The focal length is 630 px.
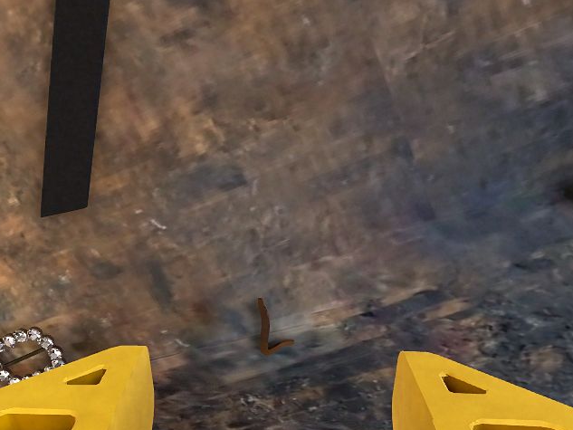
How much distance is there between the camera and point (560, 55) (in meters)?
0.187

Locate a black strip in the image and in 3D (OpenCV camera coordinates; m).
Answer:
[76, 46], at (-0.064, -0.051, 0.185)

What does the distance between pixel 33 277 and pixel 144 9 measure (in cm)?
10.8

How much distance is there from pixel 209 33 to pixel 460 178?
91 mm

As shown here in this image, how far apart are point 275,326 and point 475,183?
87 mm

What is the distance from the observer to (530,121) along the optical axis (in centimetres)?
19.7

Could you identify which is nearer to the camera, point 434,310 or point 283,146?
point 283,146

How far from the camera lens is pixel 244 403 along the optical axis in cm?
25.1

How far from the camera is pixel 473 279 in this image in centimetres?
22.2

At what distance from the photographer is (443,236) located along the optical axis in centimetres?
21.5

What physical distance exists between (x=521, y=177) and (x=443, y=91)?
39 mm

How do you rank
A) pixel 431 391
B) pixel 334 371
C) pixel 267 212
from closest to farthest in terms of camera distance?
1. pixel 431 391
2. pixel 267 212
3. pixel 334 371

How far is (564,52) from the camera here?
0.614ft

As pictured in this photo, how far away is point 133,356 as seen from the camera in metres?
0.089

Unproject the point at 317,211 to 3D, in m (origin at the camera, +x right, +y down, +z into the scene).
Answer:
(0.010, -0.001, 0.211)

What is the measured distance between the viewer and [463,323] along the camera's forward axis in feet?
0.758

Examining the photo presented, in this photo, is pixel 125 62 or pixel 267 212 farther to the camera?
pixel 267 212

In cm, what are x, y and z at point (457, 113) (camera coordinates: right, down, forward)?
(5.2, -3.1, 19.6)

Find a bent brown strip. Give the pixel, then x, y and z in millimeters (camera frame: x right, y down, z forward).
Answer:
(263, 310), at (-8, 35, 228)
